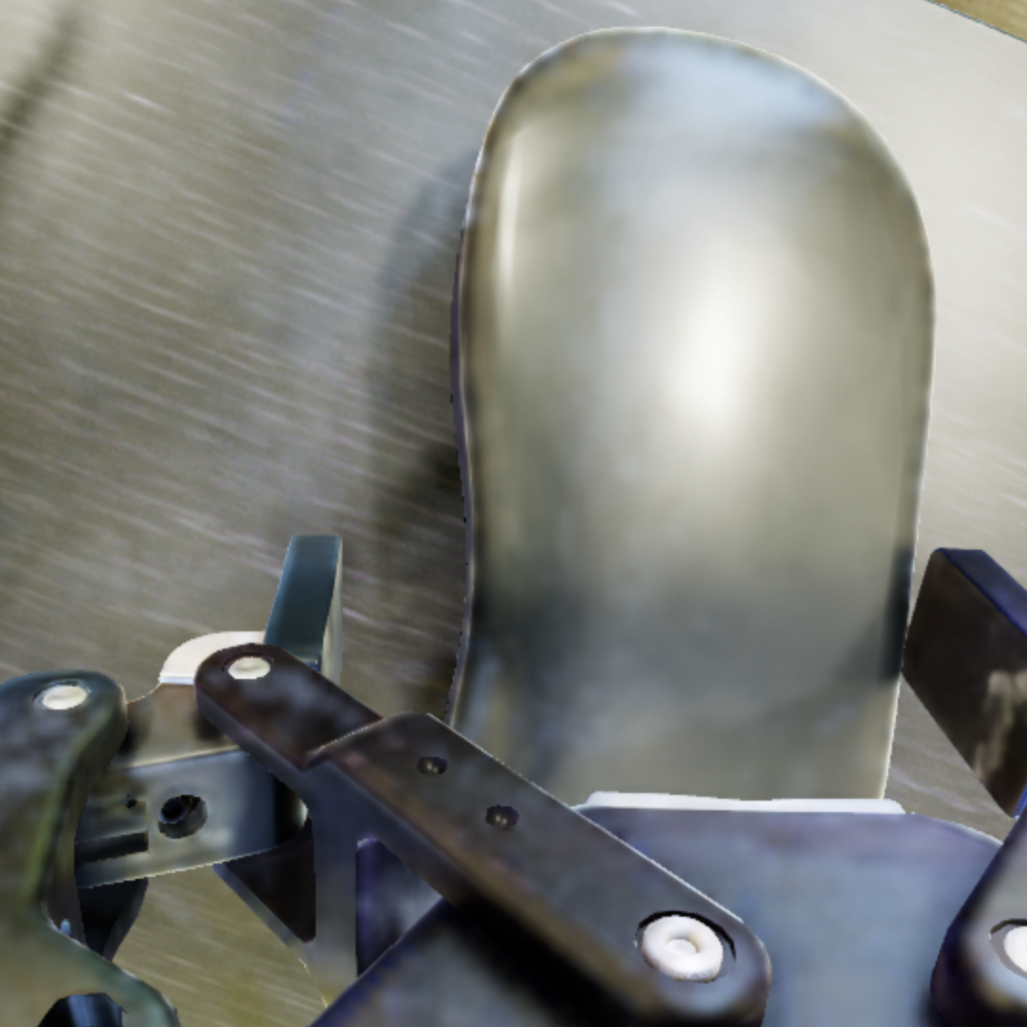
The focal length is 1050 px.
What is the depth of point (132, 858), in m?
0.112
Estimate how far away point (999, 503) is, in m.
0.199
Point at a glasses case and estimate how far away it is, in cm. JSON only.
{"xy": [704, 179], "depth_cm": 14.7}
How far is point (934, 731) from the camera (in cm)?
20.5
